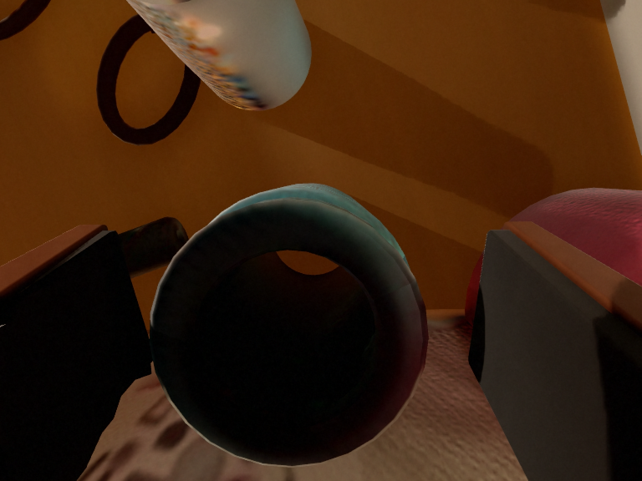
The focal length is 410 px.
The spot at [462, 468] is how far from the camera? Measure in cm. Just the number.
9.6
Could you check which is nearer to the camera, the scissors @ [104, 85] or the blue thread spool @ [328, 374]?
blue thread spool
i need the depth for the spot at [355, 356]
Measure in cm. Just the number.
7.7
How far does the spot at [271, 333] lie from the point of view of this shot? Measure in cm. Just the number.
9.6
